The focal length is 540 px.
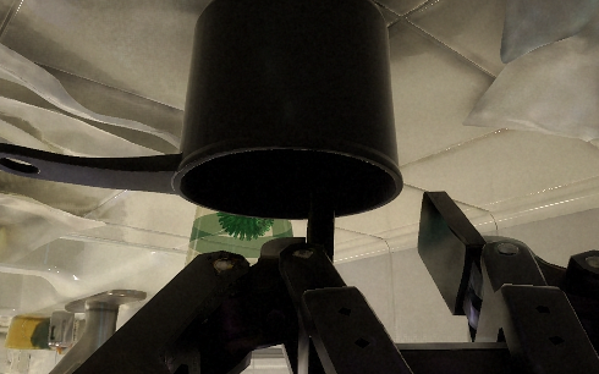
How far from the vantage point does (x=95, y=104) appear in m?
0.25

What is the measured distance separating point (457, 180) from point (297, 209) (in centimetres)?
17.4

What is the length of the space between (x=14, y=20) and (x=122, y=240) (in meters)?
0.34

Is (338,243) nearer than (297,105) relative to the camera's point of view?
No

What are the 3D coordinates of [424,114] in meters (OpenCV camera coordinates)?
(0.061, -0.035, 0.265)

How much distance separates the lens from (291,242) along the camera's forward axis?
0.461 ft

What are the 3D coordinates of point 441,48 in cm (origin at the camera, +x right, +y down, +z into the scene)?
(5.6, -5.4, 21.5)

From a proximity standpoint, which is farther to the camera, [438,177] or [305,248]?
[438,177]

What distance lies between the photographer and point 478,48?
0.698 feet

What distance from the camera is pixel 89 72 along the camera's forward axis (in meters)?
0.23

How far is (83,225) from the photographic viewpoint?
0.43 meters

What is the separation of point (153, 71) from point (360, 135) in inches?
4.40

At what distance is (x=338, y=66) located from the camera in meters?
0.16

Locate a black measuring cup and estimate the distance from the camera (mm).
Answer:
(248, 113), 151 mm

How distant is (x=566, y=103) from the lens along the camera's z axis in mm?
226

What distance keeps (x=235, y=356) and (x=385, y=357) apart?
0.164ft

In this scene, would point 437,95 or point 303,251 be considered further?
point 437,95

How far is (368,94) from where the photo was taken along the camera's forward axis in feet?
0.53
